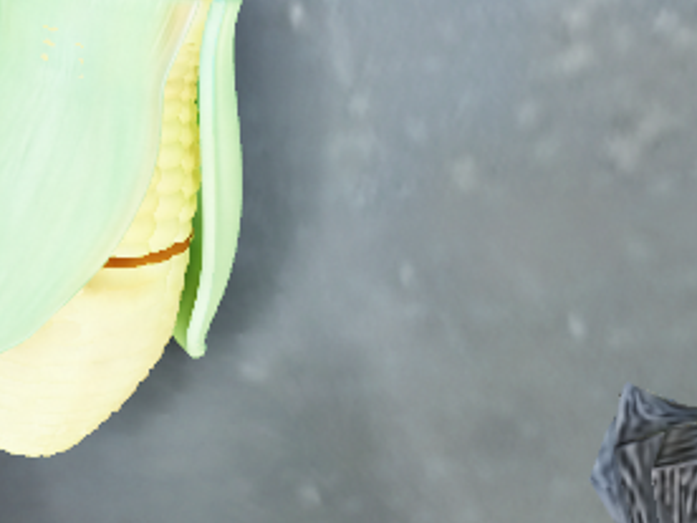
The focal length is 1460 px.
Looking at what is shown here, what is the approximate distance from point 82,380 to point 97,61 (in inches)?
1.84

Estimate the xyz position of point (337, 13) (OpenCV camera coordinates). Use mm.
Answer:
(-2, -37, 222)

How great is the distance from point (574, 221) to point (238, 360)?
0.192 ft

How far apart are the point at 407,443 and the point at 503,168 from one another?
48mm

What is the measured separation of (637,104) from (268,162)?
0.185 ft

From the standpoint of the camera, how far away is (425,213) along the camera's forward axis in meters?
0.229

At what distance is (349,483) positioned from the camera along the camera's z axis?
0.243m

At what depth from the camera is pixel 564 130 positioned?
0.734 ft

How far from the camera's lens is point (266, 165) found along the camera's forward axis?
0.753 ft

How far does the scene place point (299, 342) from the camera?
23.7 cm

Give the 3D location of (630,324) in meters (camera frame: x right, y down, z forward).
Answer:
(0.044, 0.010, 0.231)

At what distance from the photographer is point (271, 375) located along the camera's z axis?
23.9cm

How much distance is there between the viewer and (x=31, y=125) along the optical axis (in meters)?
0.188

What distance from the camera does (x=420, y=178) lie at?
0.747 ft

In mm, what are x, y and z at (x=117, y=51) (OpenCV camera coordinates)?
(-30, -27, 187)

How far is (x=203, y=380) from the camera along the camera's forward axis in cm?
24.1
